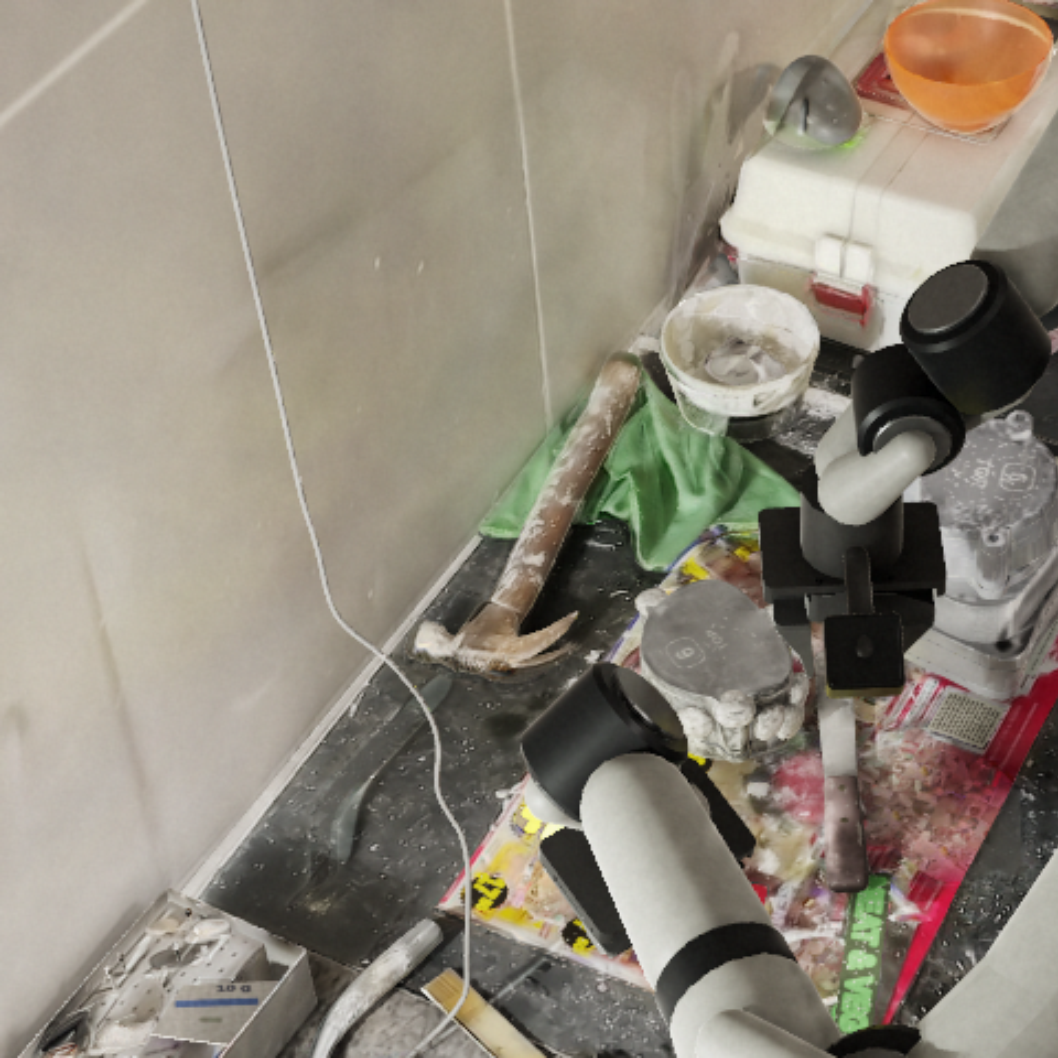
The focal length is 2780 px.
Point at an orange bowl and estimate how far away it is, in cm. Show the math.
Pixel: (929, 62)
Endpoints: (886, 67), (1048, 67)
Size in the image = 1048 - 886 = 162 px
Real size: about 11.7 cm
Depth = focal length * real size / size in the image = 2780 * 11.7 / 162 = 200.8 cm
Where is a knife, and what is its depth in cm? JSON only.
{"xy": [851, 869], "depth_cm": 169.4}
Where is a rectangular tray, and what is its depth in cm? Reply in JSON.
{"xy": [263, 953], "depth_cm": 164.3}
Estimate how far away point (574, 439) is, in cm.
196.6
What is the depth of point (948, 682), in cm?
182.4
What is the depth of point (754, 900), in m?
1.238
